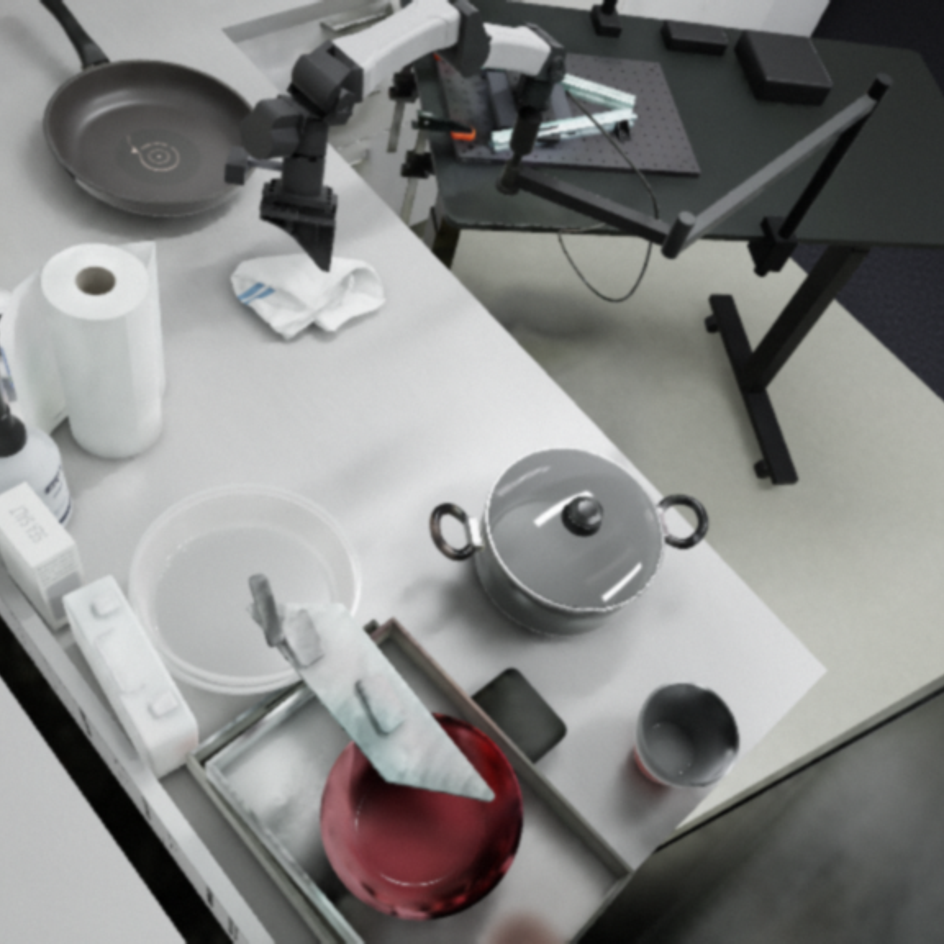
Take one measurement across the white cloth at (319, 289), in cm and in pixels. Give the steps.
Physical size ~ 20.1 cm
Opposite edges: (245, 303), (379, 279)
Apparent size = sqrt((379 - 245)**2 + (303 - 279)**2) = 136 px
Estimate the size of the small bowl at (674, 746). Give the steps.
Physical size ~ 13.2 cm
Opposite edges: (686, 680), (686, 788)
Apparent size = 788 - 680 = 108 px
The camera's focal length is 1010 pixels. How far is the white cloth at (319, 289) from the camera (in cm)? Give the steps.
Depth = focal length * physical size / apparent size = 1010 * 20.1 / 136 = 149.3 cm
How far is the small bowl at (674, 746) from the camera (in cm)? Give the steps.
Depth = focal length * physical size / apparent size = 1010 * 13.2 / 108 = 123.4 cm
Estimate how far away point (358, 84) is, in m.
1.311
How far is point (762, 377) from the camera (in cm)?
276.7
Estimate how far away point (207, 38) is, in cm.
174.7
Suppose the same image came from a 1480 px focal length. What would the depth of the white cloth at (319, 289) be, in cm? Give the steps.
Depth = focal length * physical size / apparent size = 1480 * 20.1 / 136 = 218.7 cm
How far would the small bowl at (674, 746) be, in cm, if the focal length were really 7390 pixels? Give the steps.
Depth = focal length * physical size / apparent size = 7390 * 13.2 / 108 = 903.2 cm
